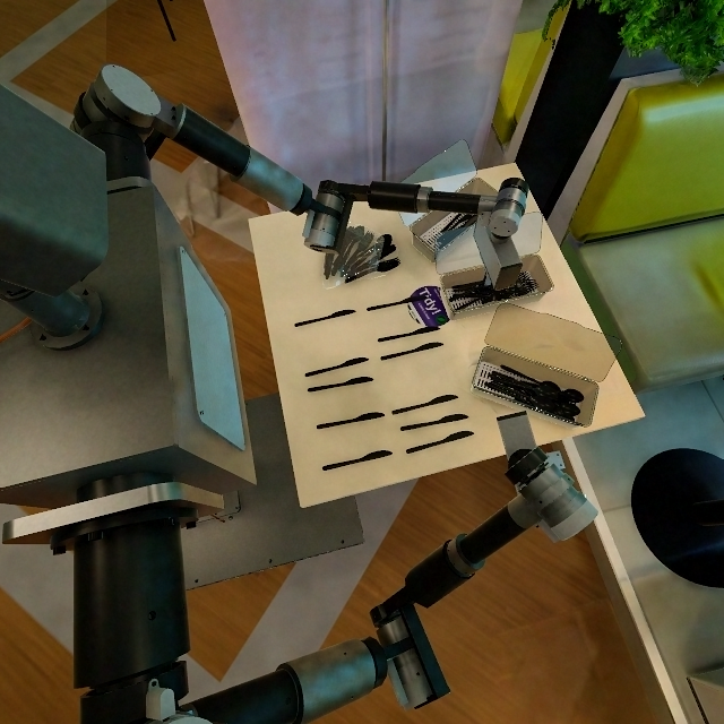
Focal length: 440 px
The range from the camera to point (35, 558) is 63.8 inches.
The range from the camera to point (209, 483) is 21.6 inches.
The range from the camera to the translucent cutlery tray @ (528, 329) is 38.3 inches.
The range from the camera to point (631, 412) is 39.7 inches.
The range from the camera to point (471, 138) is 60.4 inches.
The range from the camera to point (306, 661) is 21.3 inches.
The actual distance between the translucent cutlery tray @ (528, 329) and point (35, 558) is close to 73.5 inches.
